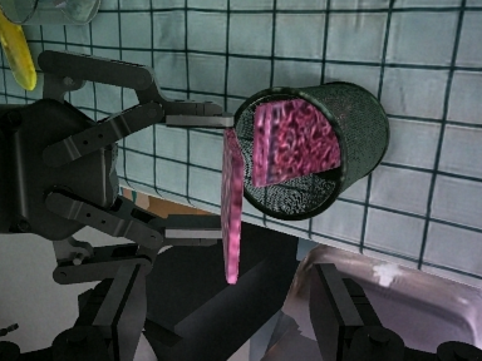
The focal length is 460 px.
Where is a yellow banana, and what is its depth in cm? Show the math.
Pixel: (24, 62)
Edges: (2, 47), (24, 38)
Size in the image = √((24 − 2)² + (47 − 38)²) = 24 px
True size ≈ 2.9 cm
Distance = focal length × true size ÷ size in the image = 460 × 2.9 ÷ 24 = 55.6 cm
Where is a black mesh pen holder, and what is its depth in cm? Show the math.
Pixel: (357, 166)
Edges: (308, 86), (319, 214)
Size in the image = √((319 − 308)² + (214 − 86)²) = 128 px
True size ≈ 8.4 cm
Distance = focal length × true size ÷ size in the image = 460 × 8.4 ÷ 128 = 30.2 cm
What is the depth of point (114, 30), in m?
0.497
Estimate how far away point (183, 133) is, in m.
0.476
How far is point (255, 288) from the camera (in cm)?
73.6
